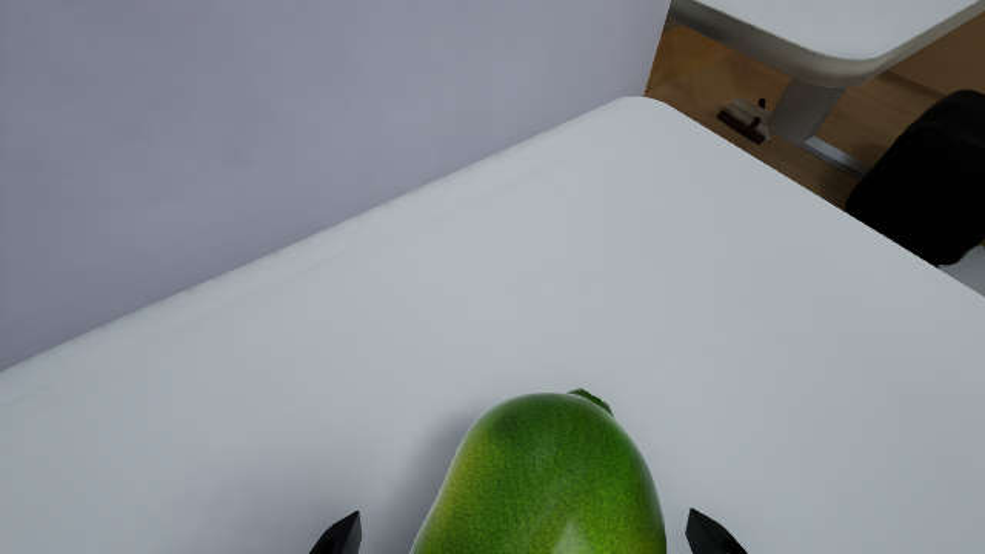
The distance separating the point at (x=50, y=137) from the fingertips is 19.9 centimetres.
To aim the arm at the point at (x=60, y=525), jog it 16.5 centimetres to the left and 2.9 centimetres down.
Measured sideways from the fingers, the position of the point at (x=591, y=65) is 5.4 centimetres to the right.
In the gripper frame, the vertical correction needed to align with the point at (x=591, y=65) is 14.4 centimetres up.
